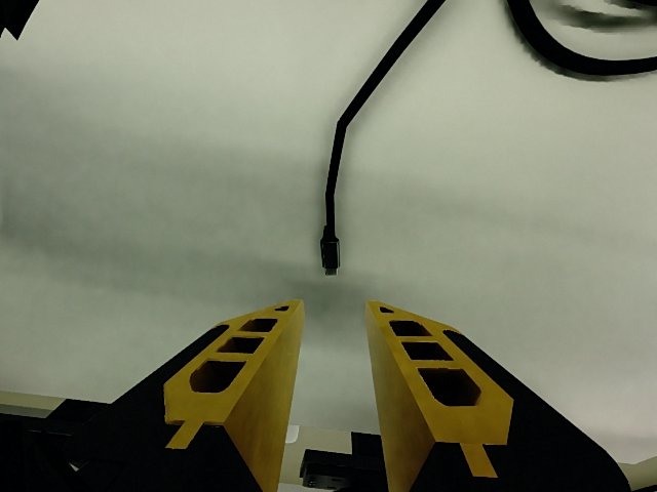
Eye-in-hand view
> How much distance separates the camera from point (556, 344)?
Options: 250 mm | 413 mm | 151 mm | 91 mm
151 mm
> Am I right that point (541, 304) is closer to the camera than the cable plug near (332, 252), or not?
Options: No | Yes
No
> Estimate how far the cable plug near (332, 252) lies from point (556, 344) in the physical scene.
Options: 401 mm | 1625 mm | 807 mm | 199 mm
199 mm
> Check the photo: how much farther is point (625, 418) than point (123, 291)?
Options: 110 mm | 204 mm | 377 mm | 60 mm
60 mm
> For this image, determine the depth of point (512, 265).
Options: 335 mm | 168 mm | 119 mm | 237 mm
119 mm
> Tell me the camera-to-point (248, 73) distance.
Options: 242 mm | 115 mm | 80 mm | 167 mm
80 mm
